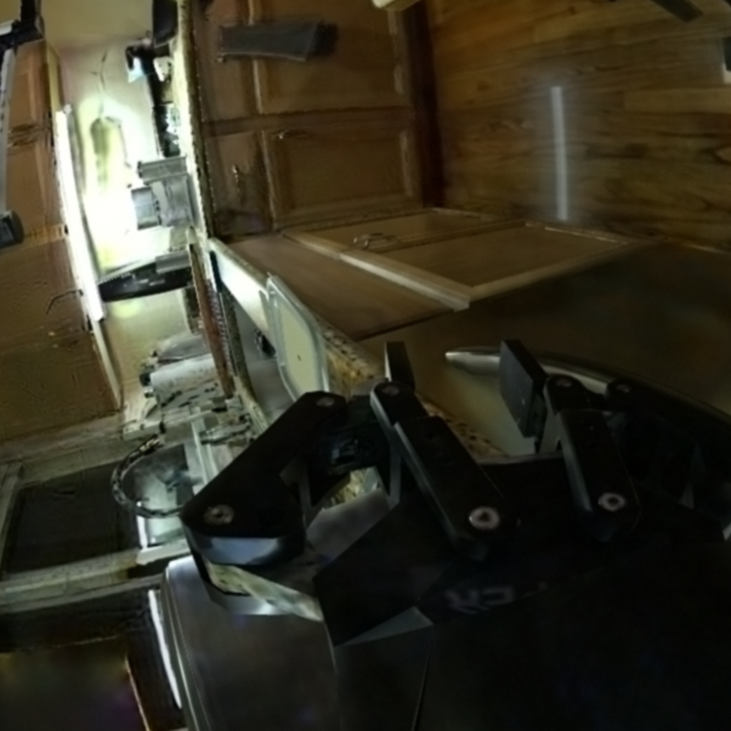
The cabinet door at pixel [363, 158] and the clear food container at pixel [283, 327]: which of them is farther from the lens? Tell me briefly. Farther: the cabinet door
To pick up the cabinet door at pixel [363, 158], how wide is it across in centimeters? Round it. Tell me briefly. Probably around 31 cm.
